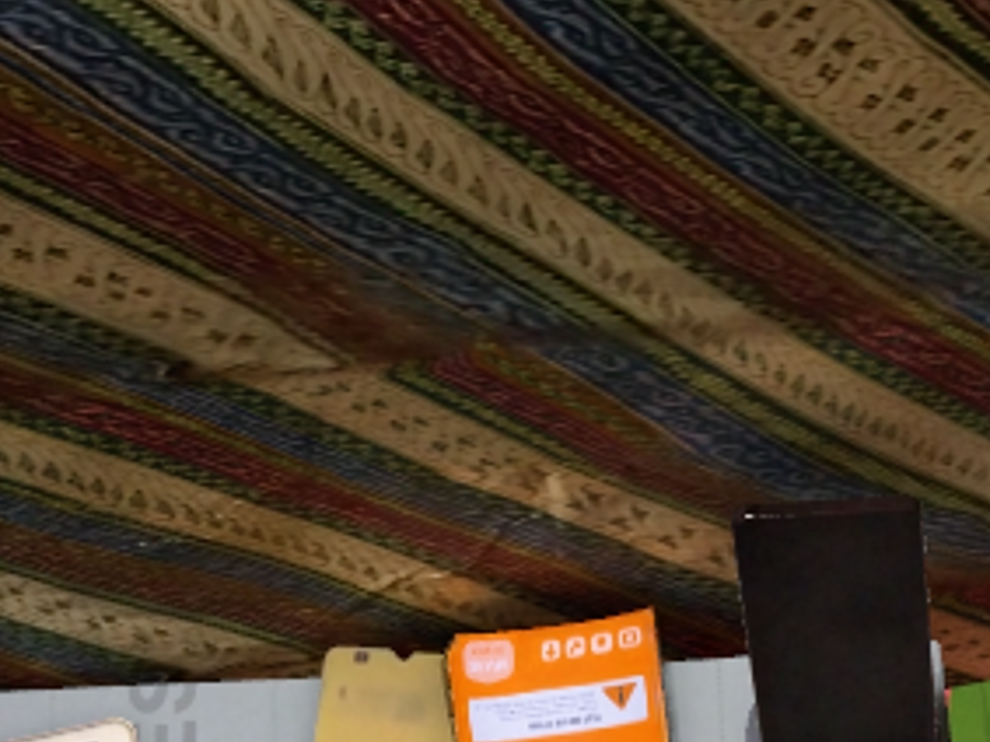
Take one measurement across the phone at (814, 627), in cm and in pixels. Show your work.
Real size ≈ 7.2 cm
Opposite edges: (745, 632), (930, 619)
Apparent size = √((930 − 745)² + (632 − 619)²) = 185 px
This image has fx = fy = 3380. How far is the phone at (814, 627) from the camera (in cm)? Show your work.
Depth = focal length × real size ÷ apparent size = 3380 × 7.2 ÷ 185 = 131.5 cm
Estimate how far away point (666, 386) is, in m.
1.225
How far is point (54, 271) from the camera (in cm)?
108.6
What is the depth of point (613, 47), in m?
0.980
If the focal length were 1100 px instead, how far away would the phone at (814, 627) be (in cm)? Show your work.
Depth = focal length × real size ÷ apparent size = 1100 × 7.2 ÷ 185 = 42.8 cm
